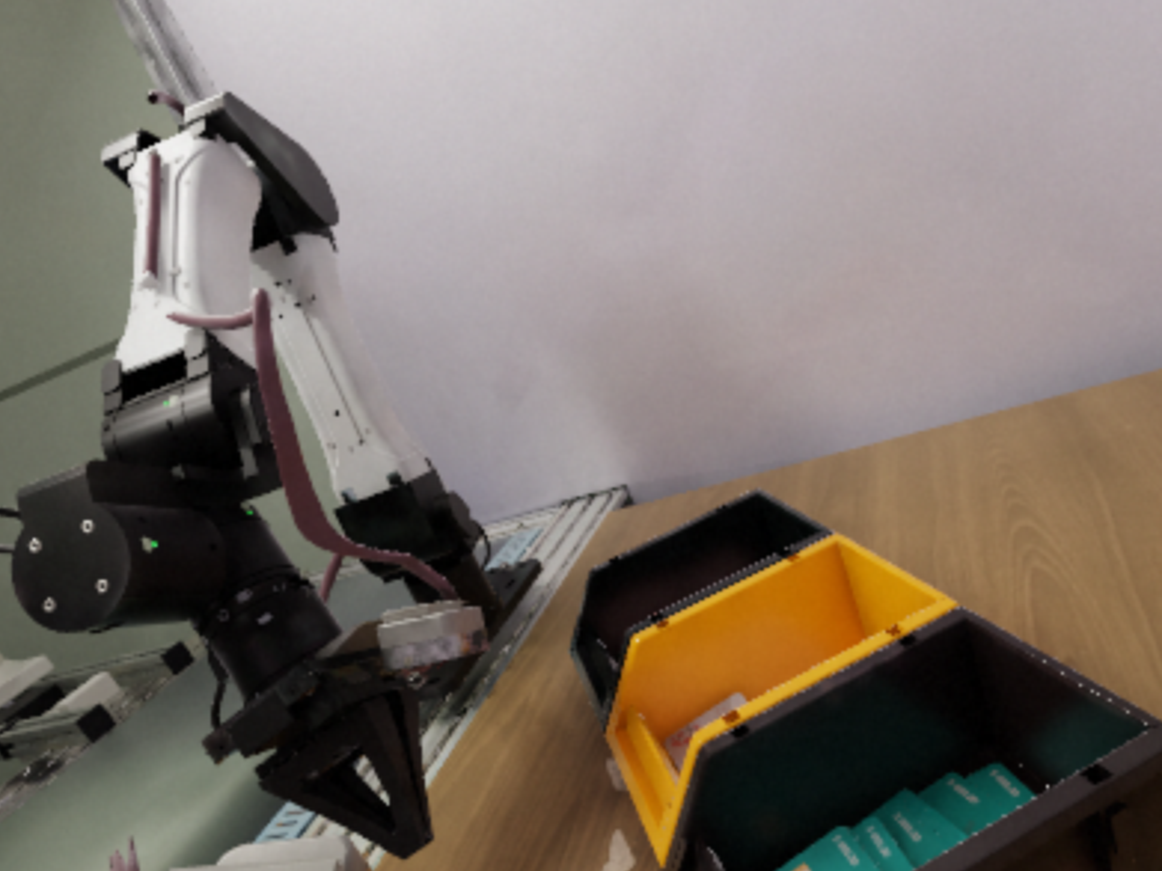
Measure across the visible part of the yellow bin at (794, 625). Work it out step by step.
True span ≈ 18.5 cm
Edges: (621, 775), (873, 553)
Span in the image = sqrt((873 - 621)^2 + (775 - 553)^2) = 336 px
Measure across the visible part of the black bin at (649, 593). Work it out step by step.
True span ≈ 18.5 cm
Edges: (576, 670), (775, 497)
Span in the image = sqrt((775 - 576)^2 + (670 - 497)^2) = 264 px
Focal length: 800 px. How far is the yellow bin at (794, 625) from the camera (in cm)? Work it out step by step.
Depth = focal length * true span / span in the image = 800 * 18.5 / 336 = 44.0 cm
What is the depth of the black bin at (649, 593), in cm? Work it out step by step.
Depth = focal length * true span / span in the image = 800 * 18.5 / 264 = 56.1 cm
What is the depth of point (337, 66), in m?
0.836
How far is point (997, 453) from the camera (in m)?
0.691
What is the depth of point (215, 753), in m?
0.373
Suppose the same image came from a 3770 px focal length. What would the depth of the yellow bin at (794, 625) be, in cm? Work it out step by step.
Depth = focal length * true span / span in the image = 3770 * 18.5 / 336 = 207.6 cm
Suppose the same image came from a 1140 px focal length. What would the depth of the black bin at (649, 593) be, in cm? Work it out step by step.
Depth = focal length * true span / span in the image = 1140 * 18.5 / 264 = 79.9 cm
